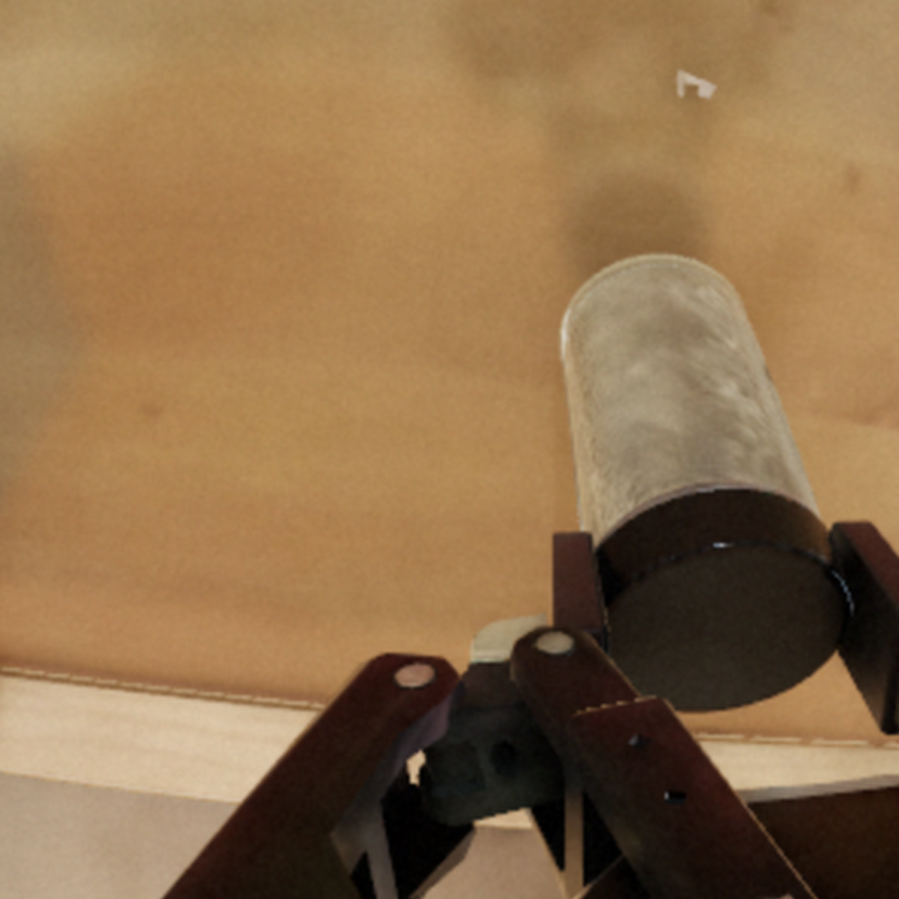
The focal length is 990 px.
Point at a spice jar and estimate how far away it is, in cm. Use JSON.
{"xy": [693, 402], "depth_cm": 16.9}
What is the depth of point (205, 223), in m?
0.225
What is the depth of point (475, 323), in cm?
24.9
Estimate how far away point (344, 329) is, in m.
0.249
